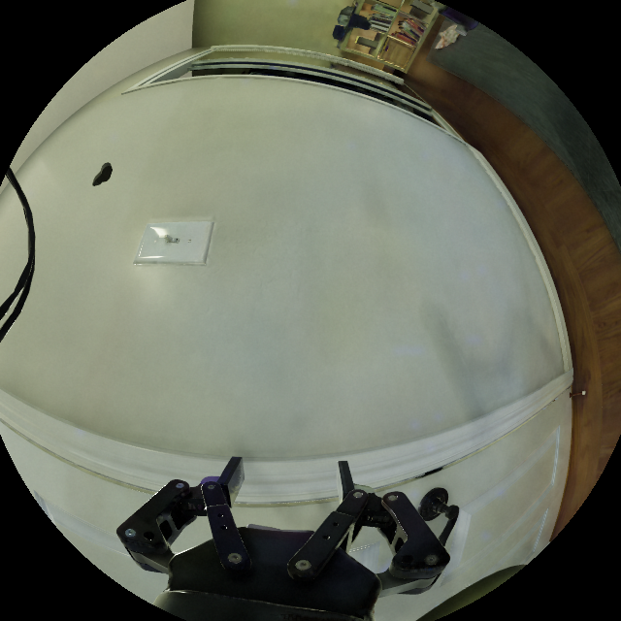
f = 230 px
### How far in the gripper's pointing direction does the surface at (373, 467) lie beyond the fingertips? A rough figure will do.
~11cm

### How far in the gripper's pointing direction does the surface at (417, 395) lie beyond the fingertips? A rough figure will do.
~16cm

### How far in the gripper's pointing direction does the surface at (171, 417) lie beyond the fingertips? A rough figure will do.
~8cm

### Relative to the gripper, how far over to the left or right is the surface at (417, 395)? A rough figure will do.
right: 18cm

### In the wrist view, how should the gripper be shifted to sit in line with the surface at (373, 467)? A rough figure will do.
right: 10cm / down: 8cm

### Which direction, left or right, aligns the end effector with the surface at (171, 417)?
left

